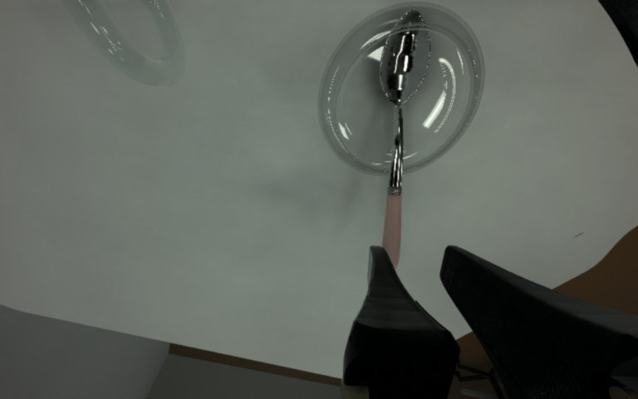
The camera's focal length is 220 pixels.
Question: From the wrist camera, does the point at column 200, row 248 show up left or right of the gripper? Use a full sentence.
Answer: Aligning the TCP with the point at column 200, row 248 requires a shift to the left.

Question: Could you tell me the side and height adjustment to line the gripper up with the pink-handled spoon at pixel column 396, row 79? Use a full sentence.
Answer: To aim the arm at the pink-handled spoon at pixel column 396, row 79, jog it 0.3 inches to the left and 3.7 inches up.

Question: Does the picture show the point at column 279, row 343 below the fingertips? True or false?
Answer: True.

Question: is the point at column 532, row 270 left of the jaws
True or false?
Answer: False

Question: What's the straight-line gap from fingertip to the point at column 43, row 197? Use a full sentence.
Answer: Distance from the claw tips to the point at column 43, row 197 is estimated at 11.5 inches.

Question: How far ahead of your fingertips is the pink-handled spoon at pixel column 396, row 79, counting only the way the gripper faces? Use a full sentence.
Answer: The gripper's remaining advance to be level with the pink-handled spoon at pixel column 396, row 79 is 1.4 inches.

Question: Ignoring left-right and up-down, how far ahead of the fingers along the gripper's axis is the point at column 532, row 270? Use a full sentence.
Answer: The approach-axis offset between the TCP and the point at column 532, row 270 is 3.5 inches.

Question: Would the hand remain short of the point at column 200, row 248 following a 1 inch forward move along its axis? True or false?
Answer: True

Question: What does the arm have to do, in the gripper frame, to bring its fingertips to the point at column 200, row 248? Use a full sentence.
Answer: The fingertips will meet the point at column 200, row 248 after a gripper-frame move of 6.7 inches to the left, 1.8 inches down and 3.2 inches forward.

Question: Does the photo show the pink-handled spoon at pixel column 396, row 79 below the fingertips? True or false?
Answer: False.

